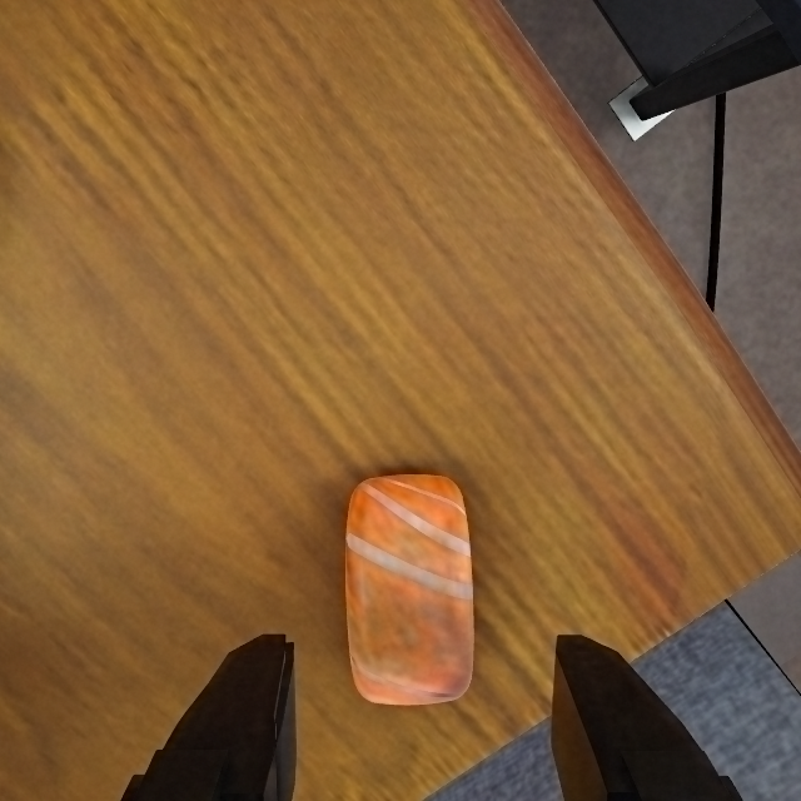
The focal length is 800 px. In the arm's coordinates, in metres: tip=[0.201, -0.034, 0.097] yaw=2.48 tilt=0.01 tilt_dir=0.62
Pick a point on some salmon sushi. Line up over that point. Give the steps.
Salmon sushi: pixel (418, 605)
Where the gripper would land: (421, 639)
Offset right in the image: about -0.001 m
Offset up in the image: about 0.008 m
Image right, in the arm's axes = (cos(yaw), sin(yaw)) = (cos(2.48), sin(2.48)) = (-0.789, 0.614)
Image up, in the arm's axes = (-sin(yaw), cos(yaw)) = (-0.614, -0.789)
Move = offset right * image right + offset up * image up = -0.001 * (-0.789, 0.614) + 0.008 * (-0.614, -0.789) = (-0.004, -0.007) m
New position = tip + move = (0.201, -0.034) + (-0.004, -0.007) = (0.197, -0.041) m
Distance to move = sqrt((-0.004)^2 + (-0.007)^2) = 0.008 m
Already lined up (within 0.02 m)? 0.008 < 0.02, so yes
